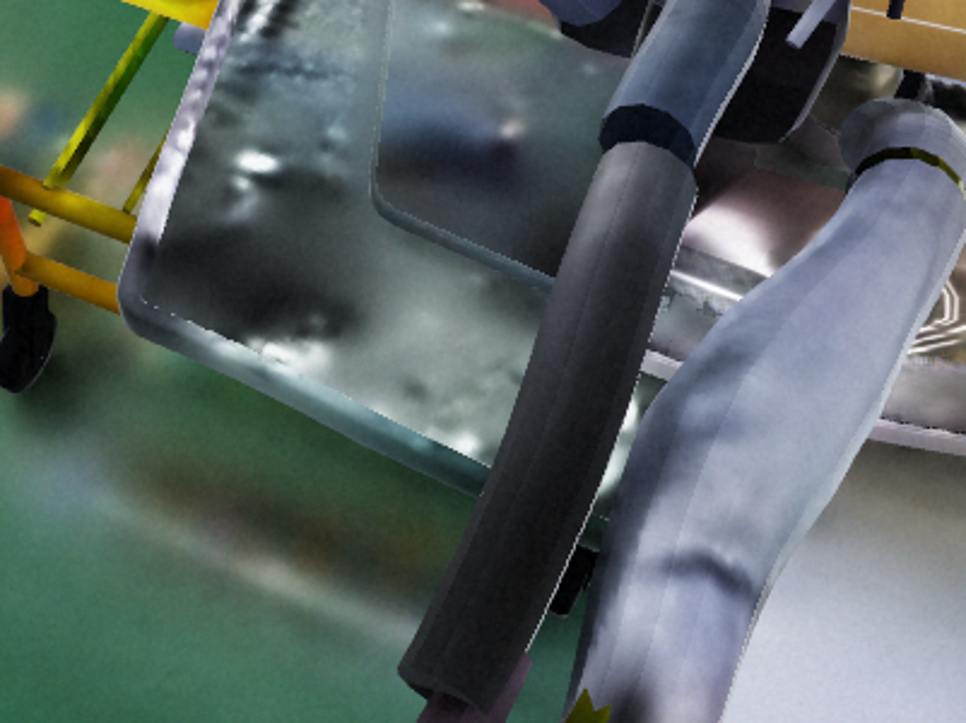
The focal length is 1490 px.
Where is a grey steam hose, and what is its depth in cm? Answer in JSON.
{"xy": [774, 379], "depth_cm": 22.6}
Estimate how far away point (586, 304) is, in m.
0.214
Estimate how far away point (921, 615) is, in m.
0.369
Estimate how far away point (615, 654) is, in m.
0.195
